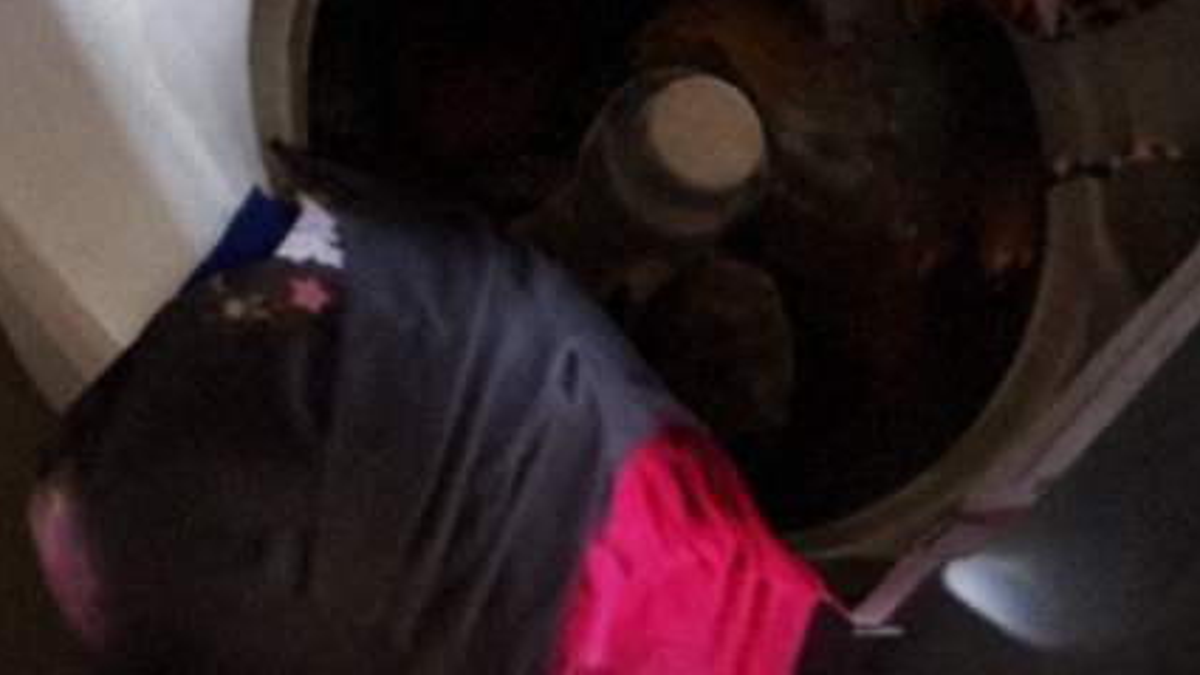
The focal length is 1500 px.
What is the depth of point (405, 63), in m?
1.158
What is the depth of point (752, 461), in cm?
108.0
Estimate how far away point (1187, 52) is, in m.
0.845
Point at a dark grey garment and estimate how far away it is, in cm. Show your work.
Pixel: (241, 453)
Edge pixels: (137, 339), (559, 626)
Size in the image = sqrt((559 - 137)^2 + (626 - 339)^2) = 510 px
Physical size ≈ 15.1 cm
Depth = focal length * physical size / size in the image = 1500 * 15.1 / 510 = 44.4 cm
